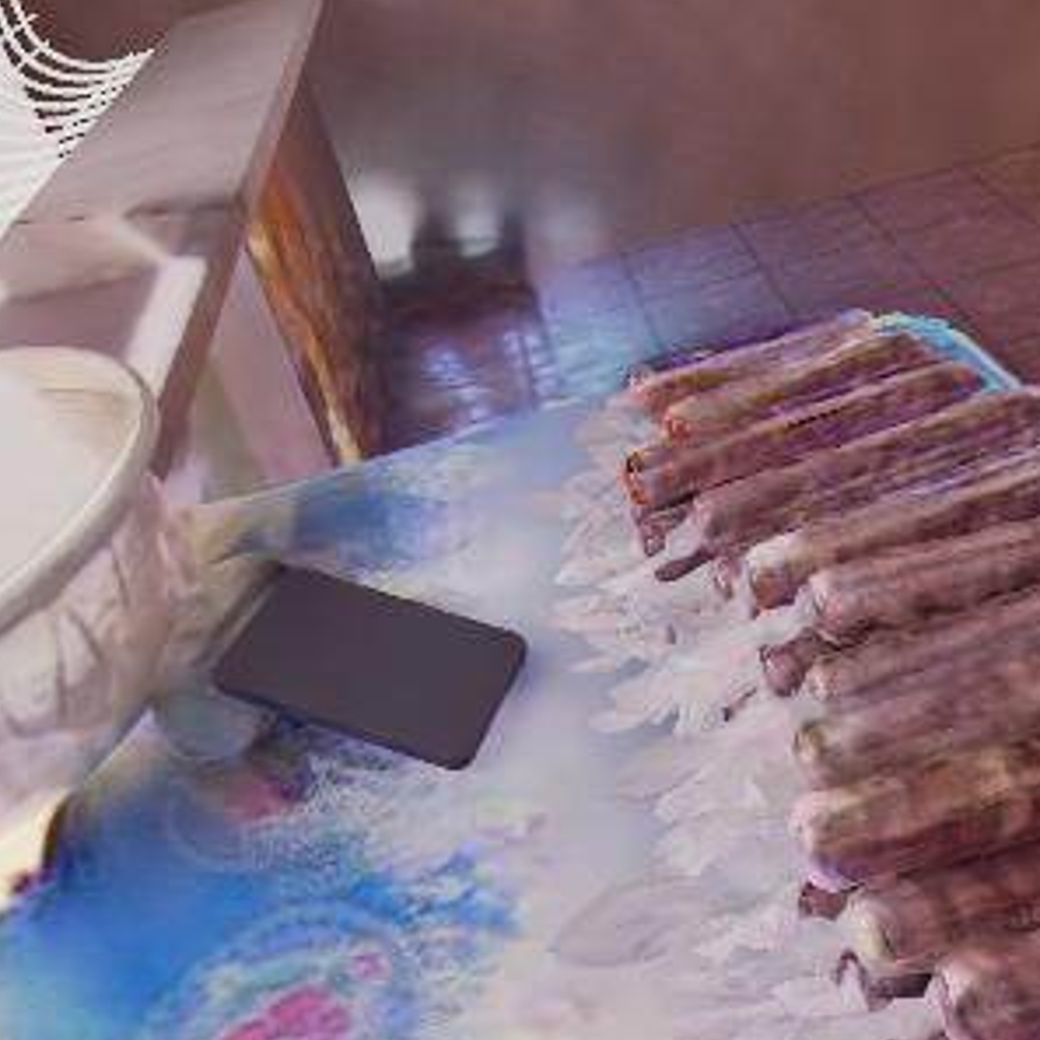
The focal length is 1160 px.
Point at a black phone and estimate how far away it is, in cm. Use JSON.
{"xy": [379, 653], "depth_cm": 48.5}
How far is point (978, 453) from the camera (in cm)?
37.5
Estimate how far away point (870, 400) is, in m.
0.407
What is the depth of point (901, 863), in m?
0.244
